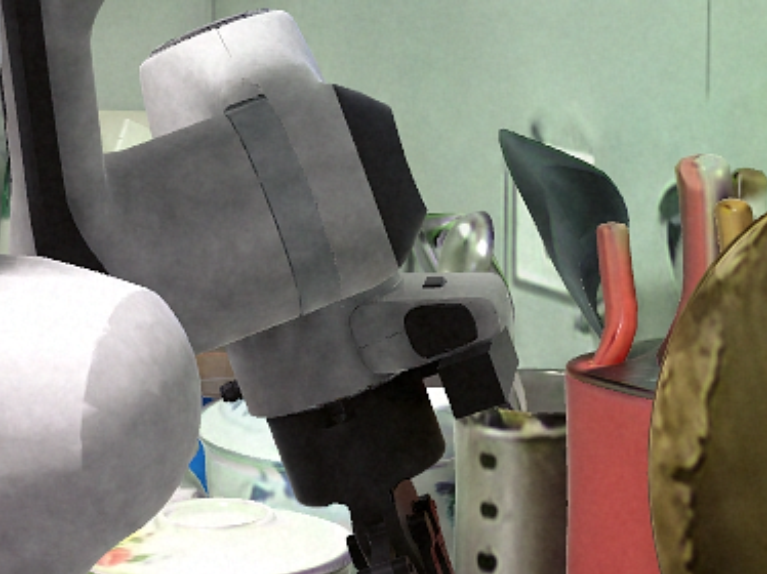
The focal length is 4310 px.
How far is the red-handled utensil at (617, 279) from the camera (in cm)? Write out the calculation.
Physical size ≈ 7.6 cm
Edges: (614, 364), (619, 223)
Size in pixels = sqrt((619 - 614)^2 + (364 - 223)^2) = 141 px
Depth = focal length * physical size / size in pixels = 4310 * 7.6 / 141 = 232.3 cm
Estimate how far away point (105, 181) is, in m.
1.839
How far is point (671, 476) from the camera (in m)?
2.146
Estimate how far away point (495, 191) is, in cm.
263.3
